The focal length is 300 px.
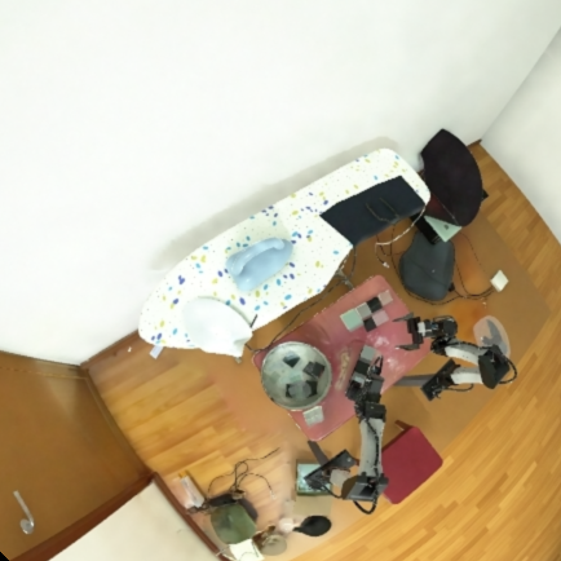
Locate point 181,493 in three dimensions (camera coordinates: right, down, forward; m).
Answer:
(-0.619, 1.273, 1.441)

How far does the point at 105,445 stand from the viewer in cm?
133.8

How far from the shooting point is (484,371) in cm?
79.4

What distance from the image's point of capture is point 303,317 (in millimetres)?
1804

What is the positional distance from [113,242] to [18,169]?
1.484ft

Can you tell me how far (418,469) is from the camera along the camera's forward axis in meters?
1.241

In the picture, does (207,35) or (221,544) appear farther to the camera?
(221,544)

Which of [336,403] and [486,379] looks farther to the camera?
[336,403]

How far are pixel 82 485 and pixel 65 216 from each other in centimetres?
116.1

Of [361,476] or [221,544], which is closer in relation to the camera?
[361,476]

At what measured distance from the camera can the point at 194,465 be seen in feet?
4.933

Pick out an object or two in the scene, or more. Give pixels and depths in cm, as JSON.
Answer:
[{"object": "ironing board", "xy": [353, 193], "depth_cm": 107.1}, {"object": "dark red stool", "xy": [397, 460], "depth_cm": 126.1}, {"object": "dark grey bag", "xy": [437, 269], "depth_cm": 189.2}, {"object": "clothes iron", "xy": [261, 256], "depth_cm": 91.3}, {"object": "round tin", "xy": [325, 385], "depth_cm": 114.0}]

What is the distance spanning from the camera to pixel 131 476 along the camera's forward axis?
1353 millimetres

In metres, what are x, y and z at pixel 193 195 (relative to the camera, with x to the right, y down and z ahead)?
(-0.299, -0.277, 0.961)

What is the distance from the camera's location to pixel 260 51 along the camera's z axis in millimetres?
579

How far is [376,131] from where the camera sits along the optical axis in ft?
4.026

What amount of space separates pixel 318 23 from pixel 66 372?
6.448ft

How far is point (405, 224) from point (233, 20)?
1.876 m
